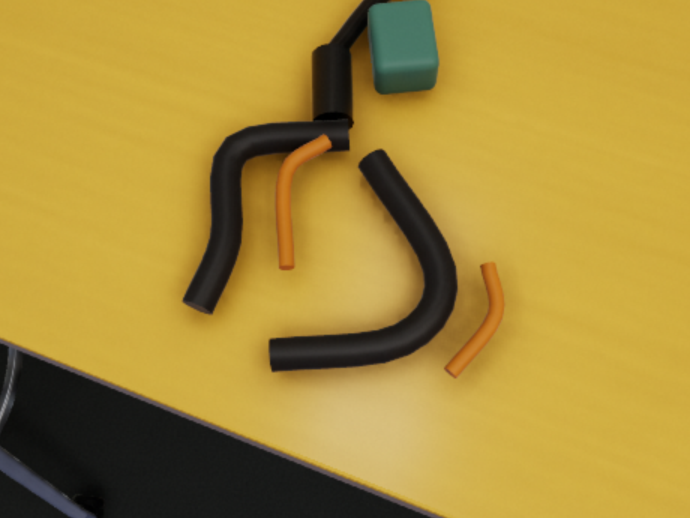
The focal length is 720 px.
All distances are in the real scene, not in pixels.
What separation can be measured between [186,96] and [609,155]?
176 mm

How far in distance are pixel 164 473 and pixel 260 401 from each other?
43.37 inches

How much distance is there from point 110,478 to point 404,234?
3.785 ft

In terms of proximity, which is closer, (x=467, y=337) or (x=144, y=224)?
(x=467, y=337)

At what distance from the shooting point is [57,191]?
295 mm

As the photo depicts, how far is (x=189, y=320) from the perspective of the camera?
0.893 ft

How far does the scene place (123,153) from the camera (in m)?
0.300

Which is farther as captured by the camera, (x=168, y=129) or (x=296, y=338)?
(x=168, y=129)

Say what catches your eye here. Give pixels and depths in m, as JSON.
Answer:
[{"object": "bent black tube", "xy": [309, 138], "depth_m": 0.284}]

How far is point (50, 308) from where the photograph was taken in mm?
276

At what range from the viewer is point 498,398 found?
0.846 ft

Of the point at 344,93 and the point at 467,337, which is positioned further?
the point at 344,93

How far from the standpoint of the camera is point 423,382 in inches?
10.27

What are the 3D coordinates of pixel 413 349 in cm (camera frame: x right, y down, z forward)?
(2.4, 3.2, 25.6)

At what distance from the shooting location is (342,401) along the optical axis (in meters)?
0.259

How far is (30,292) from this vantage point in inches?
10.97

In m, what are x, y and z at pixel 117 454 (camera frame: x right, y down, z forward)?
(-0.411, 0.353, 1.284)

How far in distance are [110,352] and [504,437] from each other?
0.148 meters
